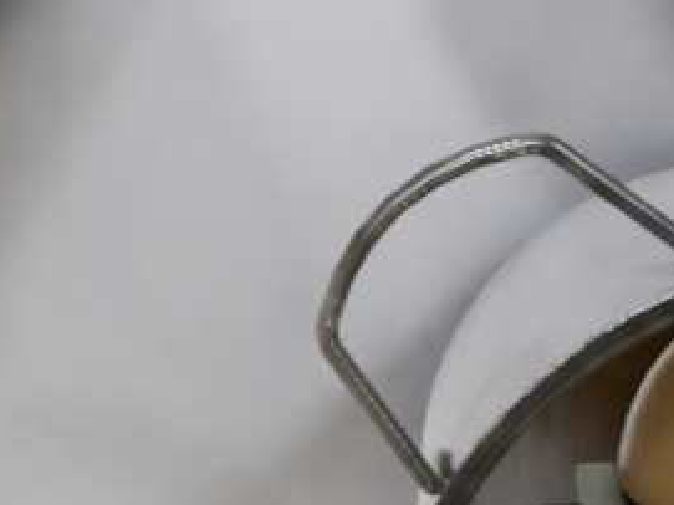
1. How far back from the lens is the point at x=85, y=294, in millimetres?
About 194mm from the camera.
2. Which is the closer of the two, the point at x=660, y=439 or the point at x=43, y=337?
The point at x=660, y=439 is nearer.
3. Is the point at x=138, y=292 more distant from the camera than 90mm? Reply YES or NO.
YES
4. Would you say the point at x=535, y=80 lies more than 70mm from where the camera is? Reply YES or NO.
YES
